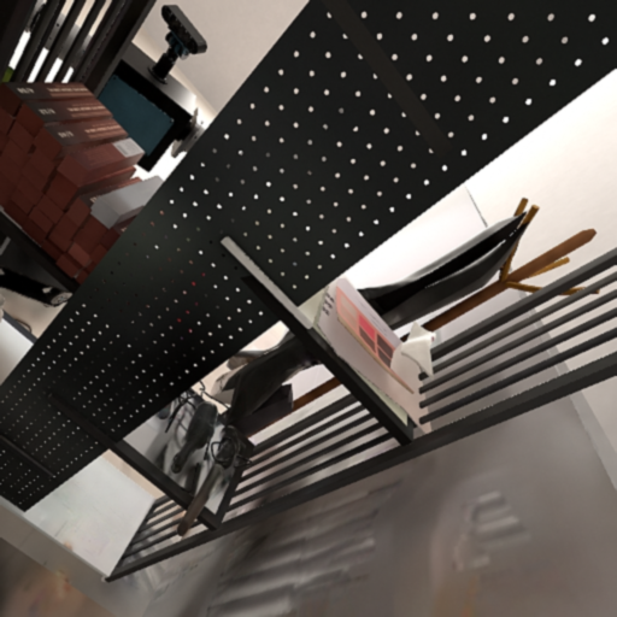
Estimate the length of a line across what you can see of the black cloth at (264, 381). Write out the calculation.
Physical size ≈ 13.0 cm
Edges: (250, 361), (272, 393)
Size in pixels = √((272 - 250)² + (393 - 361)²) = 39 px
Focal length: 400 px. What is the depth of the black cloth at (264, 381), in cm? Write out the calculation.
Depth = focal length × physical size / size in pixels = 400 × 13.0 / 39 = 133.3 cm
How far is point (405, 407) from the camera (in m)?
0.828
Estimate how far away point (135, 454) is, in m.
1.026
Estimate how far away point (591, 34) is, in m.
0.444
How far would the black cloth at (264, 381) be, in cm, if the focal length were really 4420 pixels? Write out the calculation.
Depth = focal length × physical size / size in pixels = 4420 × 13.0 / 39 = 1473.3 cm
